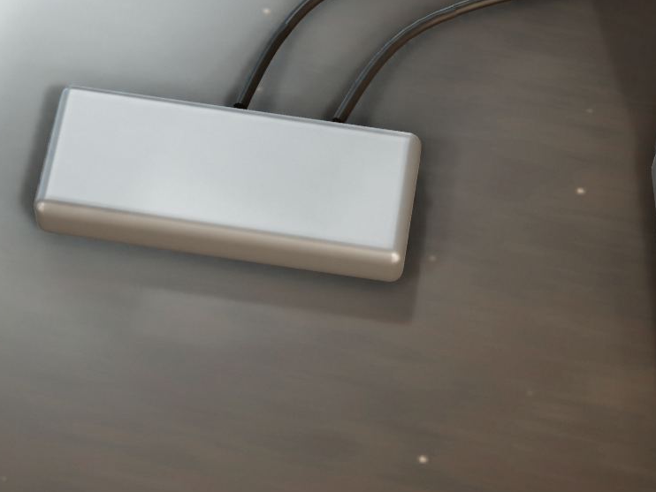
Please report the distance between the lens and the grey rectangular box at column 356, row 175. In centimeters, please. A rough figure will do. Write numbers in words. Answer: sixty-eight centimetres
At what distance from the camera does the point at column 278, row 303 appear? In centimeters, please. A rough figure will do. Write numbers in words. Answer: sixty-eight centimetres
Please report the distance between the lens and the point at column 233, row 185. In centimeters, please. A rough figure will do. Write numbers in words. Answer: sixty-seven centimetres
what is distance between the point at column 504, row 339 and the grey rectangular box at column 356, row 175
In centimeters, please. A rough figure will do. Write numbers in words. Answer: seven centimetres
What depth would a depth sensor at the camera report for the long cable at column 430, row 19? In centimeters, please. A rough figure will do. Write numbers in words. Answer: seventy-two centimetres
